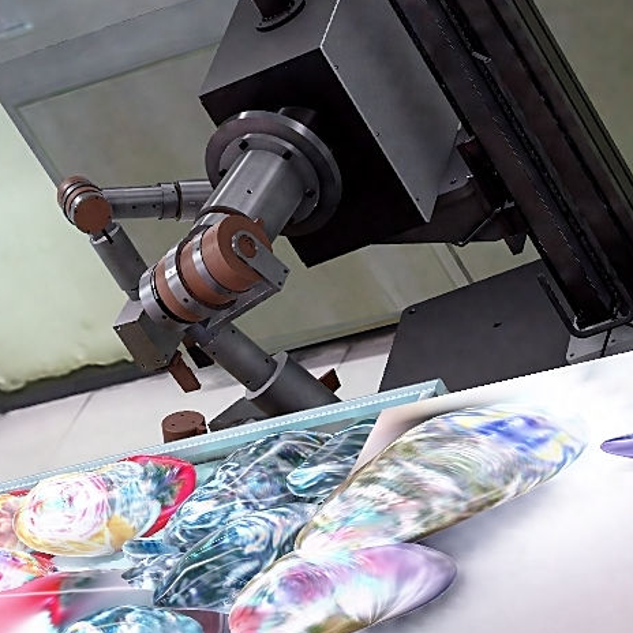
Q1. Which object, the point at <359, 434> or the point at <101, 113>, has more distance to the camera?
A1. The point at <101, 113>

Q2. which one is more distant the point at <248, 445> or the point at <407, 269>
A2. The point at <407, 269>

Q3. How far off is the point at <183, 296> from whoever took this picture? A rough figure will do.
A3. 3.9 m

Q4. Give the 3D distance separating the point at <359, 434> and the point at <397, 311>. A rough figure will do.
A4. 1.9 m

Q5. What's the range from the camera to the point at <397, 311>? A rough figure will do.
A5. 5.5 m

